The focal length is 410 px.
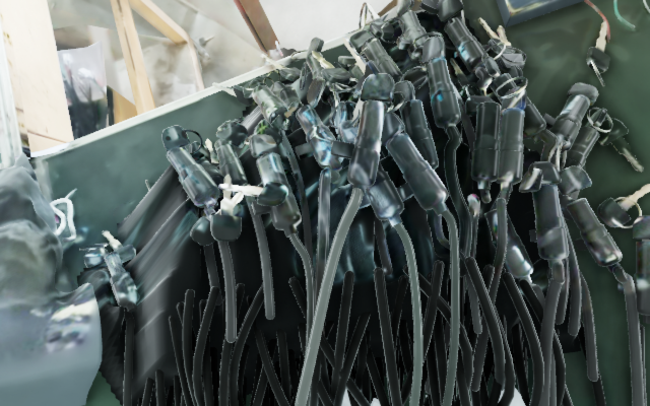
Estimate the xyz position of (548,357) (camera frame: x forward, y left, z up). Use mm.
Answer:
(308, -167, -115)

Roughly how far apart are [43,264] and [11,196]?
75mm

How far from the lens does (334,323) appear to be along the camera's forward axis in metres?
0.323

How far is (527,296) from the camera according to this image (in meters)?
0.316

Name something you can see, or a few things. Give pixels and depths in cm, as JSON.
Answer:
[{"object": "dark grey cylinder", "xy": [370, 122], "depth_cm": 27.4}, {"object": "ignition switch", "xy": [515, 106], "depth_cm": 32.2}]

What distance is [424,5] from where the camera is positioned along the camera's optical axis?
38.5cm

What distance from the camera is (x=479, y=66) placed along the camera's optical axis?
0.366 metres

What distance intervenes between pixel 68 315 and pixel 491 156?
40.9 cm

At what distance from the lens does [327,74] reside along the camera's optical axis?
34.1 cm

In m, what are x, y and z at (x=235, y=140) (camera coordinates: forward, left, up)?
(0.368, 0.080, 0.055)

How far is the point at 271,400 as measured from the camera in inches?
15.10

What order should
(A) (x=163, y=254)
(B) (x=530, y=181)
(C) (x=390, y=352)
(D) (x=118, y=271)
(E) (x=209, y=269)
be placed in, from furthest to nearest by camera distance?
(D) (x=118, y=271) → (A) (x=163, y=254) → (E) (x=209, y=269) → (B) (x=530, y=181) → (C) (x=390, y=352)

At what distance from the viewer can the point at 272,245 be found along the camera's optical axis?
0.323 meters

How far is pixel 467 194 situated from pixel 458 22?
166mm

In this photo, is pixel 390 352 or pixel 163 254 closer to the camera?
pixel 390 352

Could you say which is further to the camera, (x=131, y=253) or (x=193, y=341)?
(x=131, y=253)

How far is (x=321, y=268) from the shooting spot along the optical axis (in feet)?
0.973

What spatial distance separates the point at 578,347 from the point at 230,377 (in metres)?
0.291
